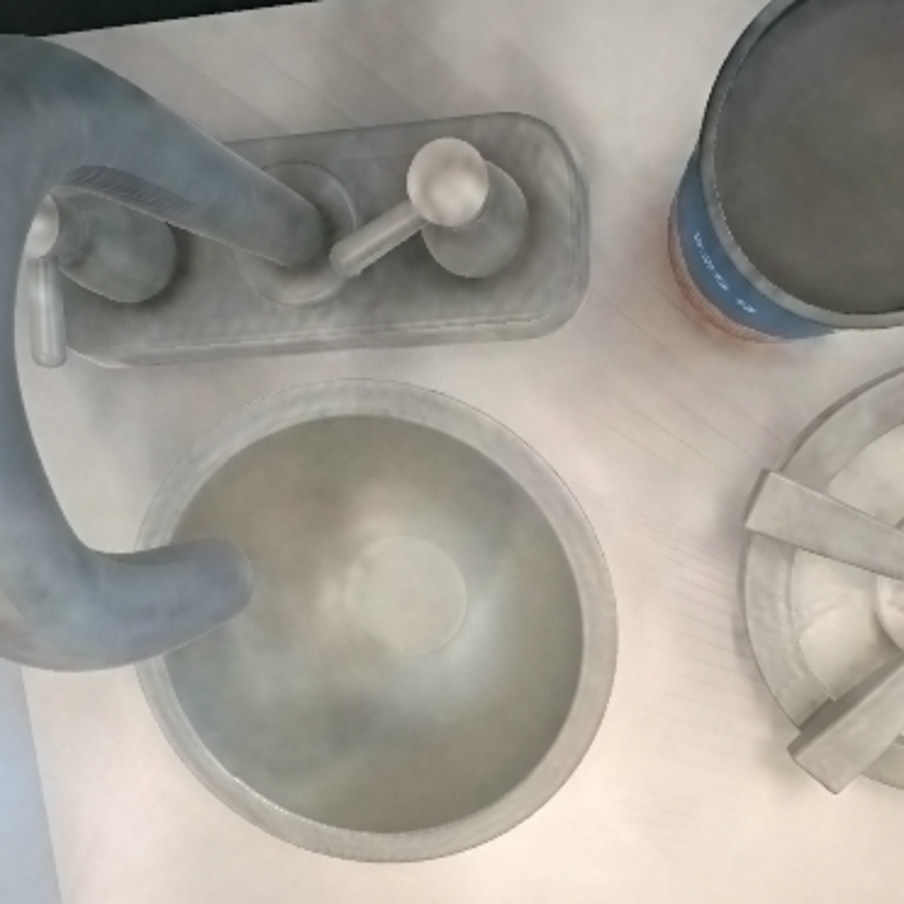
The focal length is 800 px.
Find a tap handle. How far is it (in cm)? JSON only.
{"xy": [473, 215], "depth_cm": 17.4}
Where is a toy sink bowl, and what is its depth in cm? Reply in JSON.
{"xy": [449, 681], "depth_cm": 31.4}
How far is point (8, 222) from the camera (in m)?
0.10
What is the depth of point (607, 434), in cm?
23.8
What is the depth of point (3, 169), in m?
0.10
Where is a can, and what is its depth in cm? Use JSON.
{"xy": [856, 118], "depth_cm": 14.8}
